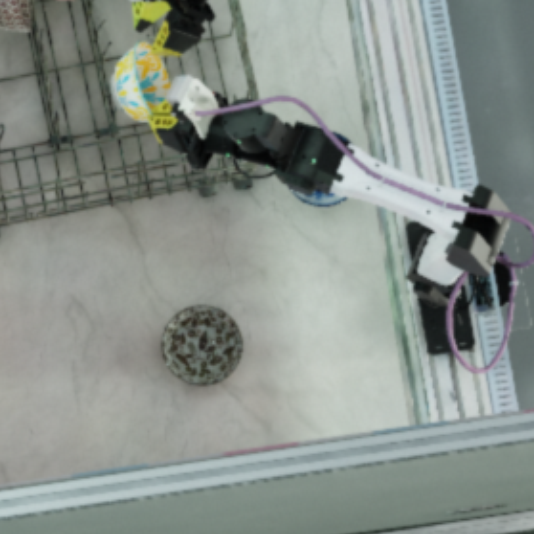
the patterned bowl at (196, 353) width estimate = 0.4 feet.
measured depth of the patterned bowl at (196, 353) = 14.5 feet.
